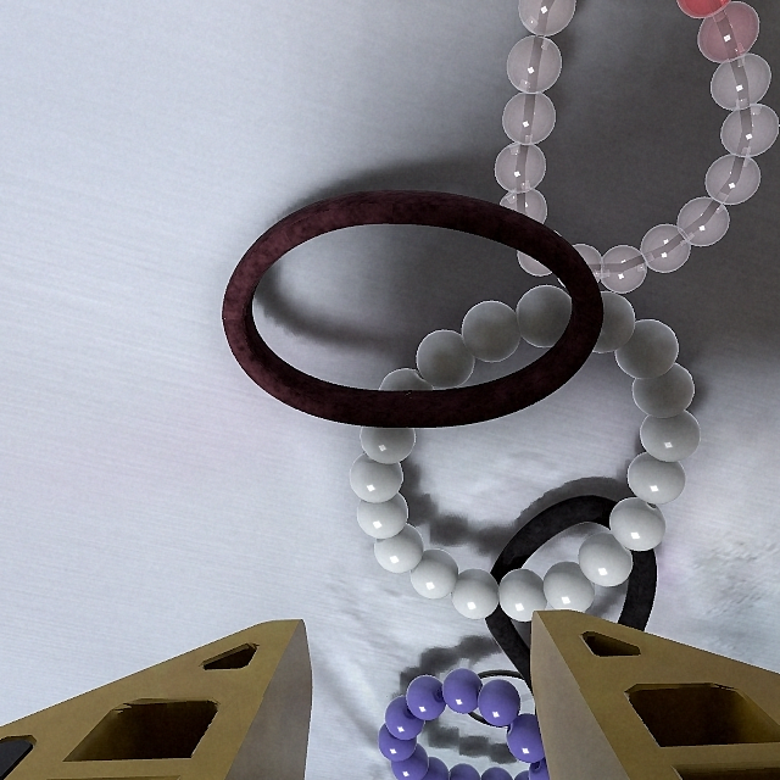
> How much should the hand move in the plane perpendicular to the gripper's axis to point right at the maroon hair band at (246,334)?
Shift it 2.7 centimeters left and 3.0 centimeters up.
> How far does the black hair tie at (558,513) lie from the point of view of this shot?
It's about 13.9 centimeters away.
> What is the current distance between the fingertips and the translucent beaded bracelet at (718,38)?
Estimated at 9.0 centimeters.
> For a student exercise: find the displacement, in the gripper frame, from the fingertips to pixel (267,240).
2.2 centimeters left, 4.5 centimeters up and 3.7 centimeters forward, gripper frame.
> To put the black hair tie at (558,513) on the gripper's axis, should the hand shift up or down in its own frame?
In the gripper frame, pointing straight at the black hair tie at (558,513) requires the gripper to move down.
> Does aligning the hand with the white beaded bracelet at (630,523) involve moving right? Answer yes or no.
Yes.
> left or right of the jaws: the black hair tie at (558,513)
That's right.
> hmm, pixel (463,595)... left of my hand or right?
Going by the photo, right.
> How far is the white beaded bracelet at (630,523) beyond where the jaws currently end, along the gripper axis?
About 3.6 centimeters.
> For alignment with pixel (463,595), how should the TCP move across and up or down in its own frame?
The sideways and vertical offset from the gripper's axis to pixel (463,595) is 1.1 centimeters right and 2.7 centimeters down.
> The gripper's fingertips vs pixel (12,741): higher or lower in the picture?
In the picture, the gripper's fingertips appear higher than pixel (12,741).
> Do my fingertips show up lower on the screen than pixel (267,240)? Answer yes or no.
Yes.
